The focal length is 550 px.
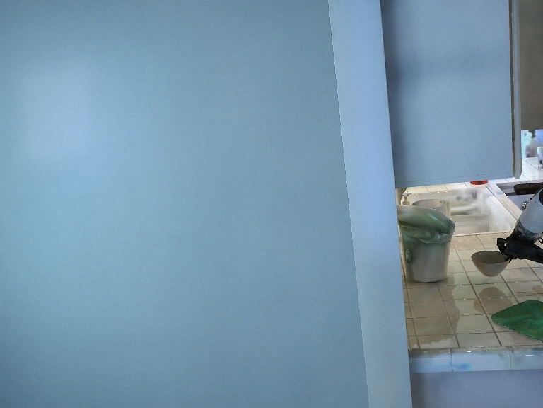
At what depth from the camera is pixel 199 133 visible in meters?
1.415

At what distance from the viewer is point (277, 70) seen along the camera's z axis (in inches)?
52.88

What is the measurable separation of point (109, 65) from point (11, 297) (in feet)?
2.500

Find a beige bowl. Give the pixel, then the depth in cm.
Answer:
(494, 263), 193.6 cm

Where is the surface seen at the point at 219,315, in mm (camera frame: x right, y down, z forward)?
(-146, 313, 1549)

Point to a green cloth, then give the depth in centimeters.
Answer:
(530, 312), 165.3 centimeters

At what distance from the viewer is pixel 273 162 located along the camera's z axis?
55.38 inches

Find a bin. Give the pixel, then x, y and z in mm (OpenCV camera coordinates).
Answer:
(431, 270), at (567, 237, 1955)

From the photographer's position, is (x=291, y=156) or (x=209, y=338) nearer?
(x=291, y=156)

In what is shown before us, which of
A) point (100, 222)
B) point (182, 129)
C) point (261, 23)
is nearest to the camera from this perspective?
point (261, 23)

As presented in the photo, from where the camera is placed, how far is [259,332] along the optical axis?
1.544 meters

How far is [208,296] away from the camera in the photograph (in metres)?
1.538

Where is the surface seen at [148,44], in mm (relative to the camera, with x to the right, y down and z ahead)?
(-307, -397, 1374)

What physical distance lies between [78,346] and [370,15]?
1234mm

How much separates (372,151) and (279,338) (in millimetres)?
580

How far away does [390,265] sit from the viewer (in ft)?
4.696

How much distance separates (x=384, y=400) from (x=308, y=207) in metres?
0.592

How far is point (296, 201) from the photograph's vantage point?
142.5 centimetres

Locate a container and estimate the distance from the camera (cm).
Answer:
(443, 238), 188.6 cm

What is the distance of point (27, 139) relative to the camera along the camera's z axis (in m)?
1.492

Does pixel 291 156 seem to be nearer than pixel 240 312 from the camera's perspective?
Yes
